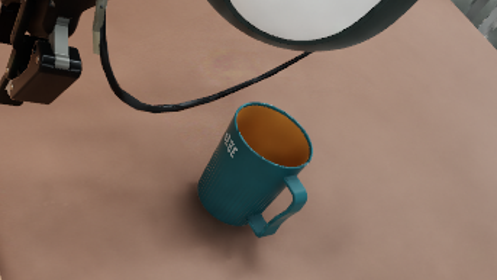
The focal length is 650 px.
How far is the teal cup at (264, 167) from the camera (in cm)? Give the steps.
Real span ≈ 11.8 cm
Endpoints: (233, 226), (292, 117)
Span in the image = √((292 − 233)² + (226 − 117)²) = 124 px
Depth = focal length × real span / span in the image = 650 × 11.8 / 124 = 61.9 cm
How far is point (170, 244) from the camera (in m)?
0.578
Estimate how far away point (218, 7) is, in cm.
27.5
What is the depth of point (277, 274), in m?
0.613
